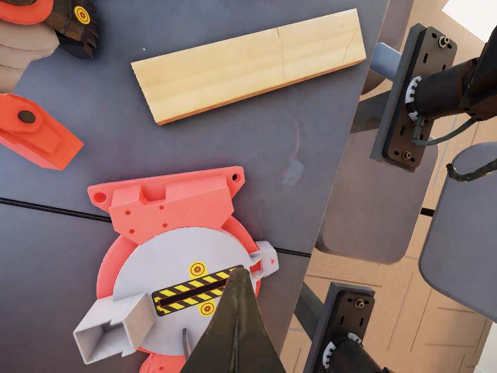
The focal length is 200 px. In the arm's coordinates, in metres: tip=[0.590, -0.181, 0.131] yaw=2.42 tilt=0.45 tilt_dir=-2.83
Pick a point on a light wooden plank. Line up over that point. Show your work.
Light wooden plank: at (265, 50)
Where the gripper would land: (216, 213)
Gap right in the picture ≈ 0.059 m
Gap up in the picture ≈ 0.187 m
Picture right, in the arm's axes = (cos(yaw), sin(yaw)) = (cos(2.42), sin(2.42)) = (-0.751, 0.661)
Picture up, in the arm's axes = (-sin(yaw), cos(yaw)) = (-0.661, -0.751)
Move = gap right × picture right + gap up × picture up = 0.059 × (-0.751, 0.661) + 0.187 × (-0.661, -0.751) = (-0.168, -0.101) m
New position = tip + move = (0.590, -0.181) + (-0.168, -0.101) = (0.422, -0.282) m
Distance to move = √((-0.168)² + (-0.101)²) = 0.196 m
Lined up before the move (within 0.02 m)? 0.196 ≥ 0.02, so no
